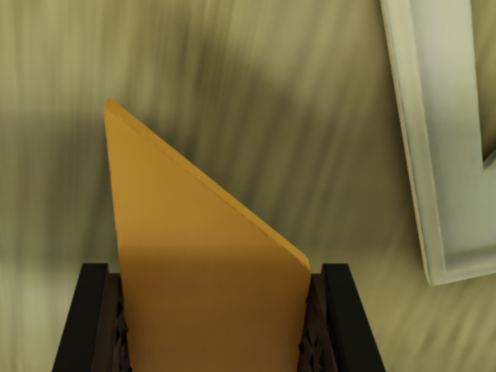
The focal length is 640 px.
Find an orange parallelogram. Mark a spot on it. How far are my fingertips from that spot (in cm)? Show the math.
Where the fingertips would meet: at (213, 320), depth ≈ 11.0 cm
Orange parallelogram: at (216, 323), depth ≈ 10.5 cm
Ahead = object depth - fingertip depth = 10.5 - 11.0 = -0.5 cm
Right of the fingertips ≈ 0.0 cm
Down from the fingertips ≈ -0.1 cm
Total distance = √(ahead² + right² + down²) = √((-0.5)² + 0.0² + (-0.1)²) = 0.5 cm
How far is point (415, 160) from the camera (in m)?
0.125
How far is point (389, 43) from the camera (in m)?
0.112
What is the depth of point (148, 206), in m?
0.090
